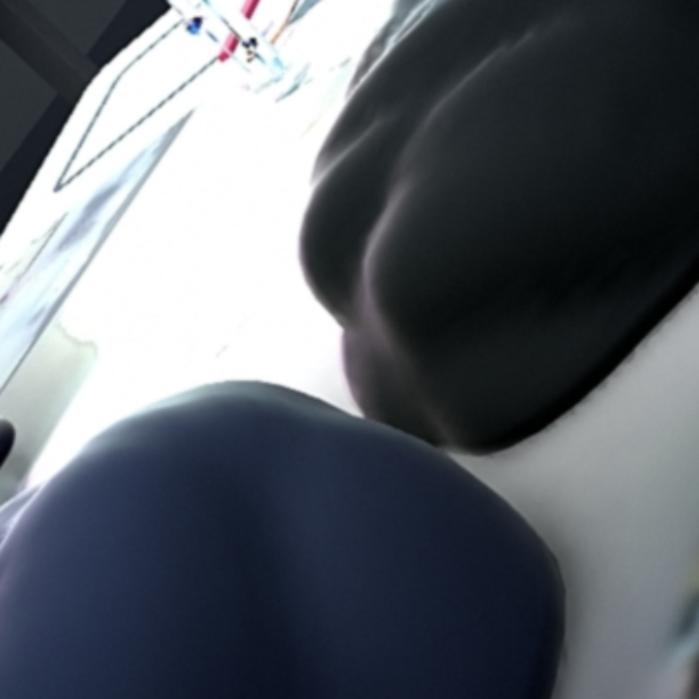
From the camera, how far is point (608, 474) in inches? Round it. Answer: 16 inches
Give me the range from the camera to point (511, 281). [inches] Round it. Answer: 17 inches
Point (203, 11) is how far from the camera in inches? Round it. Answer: 31 inches
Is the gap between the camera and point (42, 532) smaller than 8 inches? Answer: No
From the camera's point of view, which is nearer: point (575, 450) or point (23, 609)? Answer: Point (23, 609)
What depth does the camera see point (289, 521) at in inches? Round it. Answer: 14 inches
